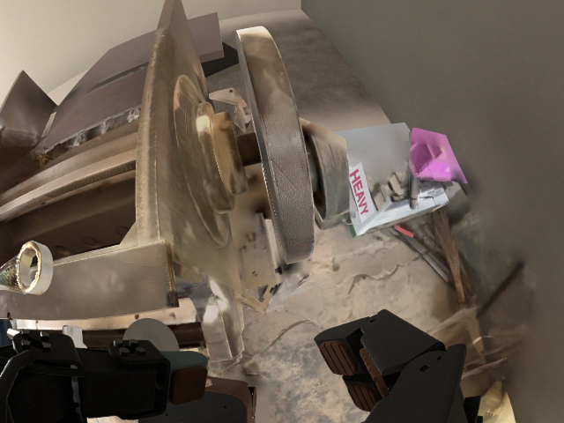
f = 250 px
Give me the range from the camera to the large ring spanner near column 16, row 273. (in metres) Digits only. 0.114
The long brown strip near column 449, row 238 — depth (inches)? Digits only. 44.1
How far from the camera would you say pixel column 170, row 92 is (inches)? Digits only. 12.4
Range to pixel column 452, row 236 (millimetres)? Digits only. 1115
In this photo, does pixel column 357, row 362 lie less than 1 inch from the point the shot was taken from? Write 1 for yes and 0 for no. 0
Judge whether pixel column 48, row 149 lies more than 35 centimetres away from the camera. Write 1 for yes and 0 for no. 1
